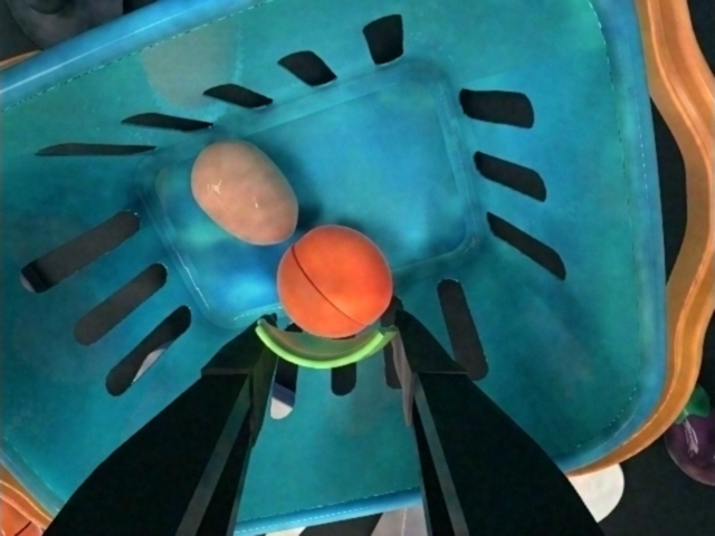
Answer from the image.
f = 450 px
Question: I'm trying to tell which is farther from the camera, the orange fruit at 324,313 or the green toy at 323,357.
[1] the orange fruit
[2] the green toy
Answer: [1]

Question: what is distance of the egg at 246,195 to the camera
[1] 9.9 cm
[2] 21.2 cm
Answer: [2]

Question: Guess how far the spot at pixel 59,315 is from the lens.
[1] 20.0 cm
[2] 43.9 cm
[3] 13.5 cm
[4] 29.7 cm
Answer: [1]

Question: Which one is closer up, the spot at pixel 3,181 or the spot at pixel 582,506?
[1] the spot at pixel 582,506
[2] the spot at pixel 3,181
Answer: [1]

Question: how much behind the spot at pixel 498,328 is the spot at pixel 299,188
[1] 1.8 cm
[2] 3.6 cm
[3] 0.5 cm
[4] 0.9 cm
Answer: [2]

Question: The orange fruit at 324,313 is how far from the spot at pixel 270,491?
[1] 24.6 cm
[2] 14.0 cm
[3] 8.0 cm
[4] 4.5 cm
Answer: [3]

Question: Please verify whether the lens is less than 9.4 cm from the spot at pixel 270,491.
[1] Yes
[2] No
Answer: [2]

